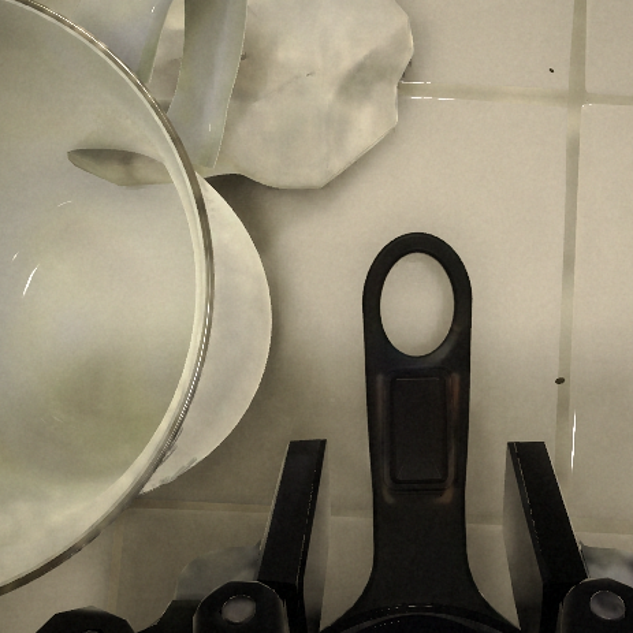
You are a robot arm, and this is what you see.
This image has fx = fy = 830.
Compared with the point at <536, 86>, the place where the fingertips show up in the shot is lower.
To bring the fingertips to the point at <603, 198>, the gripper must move 50 mm to the right, 28 mm up and 83 mm forward.
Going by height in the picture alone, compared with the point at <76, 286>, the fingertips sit lower.
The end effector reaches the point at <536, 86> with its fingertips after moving 33 mm to the right, 54 mm up and 98 mm forward.
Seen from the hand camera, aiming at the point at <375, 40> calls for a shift up.
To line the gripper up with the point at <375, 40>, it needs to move 9 mm to the left.
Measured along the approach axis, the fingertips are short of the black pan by 14 mm.
